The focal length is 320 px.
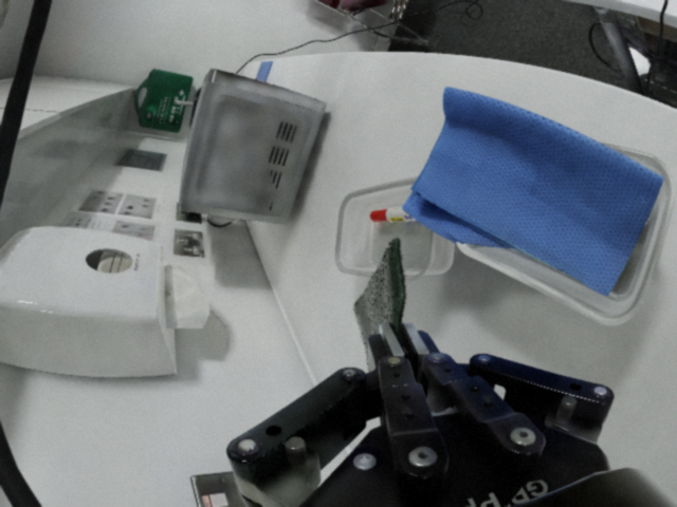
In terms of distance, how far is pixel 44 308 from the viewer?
0.982ft

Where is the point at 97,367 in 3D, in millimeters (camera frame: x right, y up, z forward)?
(-363, -172, 368)

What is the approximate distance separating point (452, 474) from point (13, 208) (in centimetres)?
82.6

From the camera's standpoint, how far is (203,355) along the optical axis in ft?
1.687

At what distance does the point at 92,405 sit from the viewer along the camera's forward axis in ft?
1.086

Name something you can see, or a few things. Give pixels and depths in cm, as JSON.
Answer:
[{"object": "blue cloth", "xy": [489, 151], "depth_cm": 24.0}, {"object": "silver microwave oven", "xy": [230, 155], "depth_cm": 56.6}]

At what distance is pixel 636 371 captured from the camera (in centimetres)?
15.4

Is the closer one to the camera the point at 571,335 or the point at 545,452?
the point at 545,452

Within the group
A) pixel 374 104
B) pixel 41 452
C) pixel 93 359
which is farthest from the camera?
pixel 374 104

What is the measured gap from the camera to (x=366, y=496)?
0.057m

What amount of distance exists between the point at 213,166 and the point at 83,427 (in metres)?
0.497

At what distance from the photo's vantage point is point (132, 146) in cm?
136.8

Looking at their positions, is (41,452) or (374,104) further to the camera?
(374,104)

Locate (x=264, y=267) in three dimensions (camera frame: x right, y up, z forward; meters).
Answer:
(-0.198, -0.038, 0.848)

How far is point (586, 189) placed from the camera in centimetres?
17.8

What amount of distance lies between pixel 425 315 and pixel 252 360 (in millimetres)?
346

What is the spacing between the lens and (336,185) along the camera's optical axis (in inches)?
22.23

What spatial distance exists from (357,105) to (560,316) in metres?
0.472
